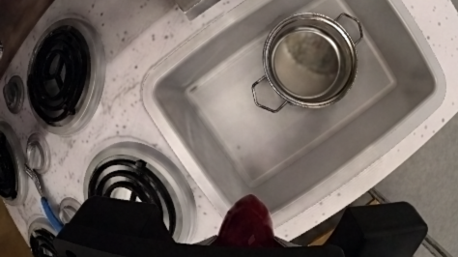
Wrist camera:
need to line up on the silver metal pot at column 323, row 47, how much each way
Answer:
right by 88 mm, up by 109 mm
Forward distance along the approach axis, fingertips to the stove knob at column 36, row 160?
Answer:
approx. 77 mm
Tell me the horizontal and vertical moves to align the end effector with the stove knob at column 36, row 160.
Answer:
left by 259 mm, up by 3 mm
Is the blue-handled fork at column 57, row 224 positioned to the left or right of the gripper in this frame?
Answer:
left
Would a 400 mm advance of the TCP along its approach vector fall short of the silver metal pot at column 323, row 47? (yes/no)
Answer:
no
Give the along-axis distance from the fingertip plane to the blue-handled fork at column 57, row 224.
Answer:
approx. 45 mm
Identify whether the end effector should move up or down in the wrist image to point at the blue-handled fork at column 57, row 224.
Answer:
down
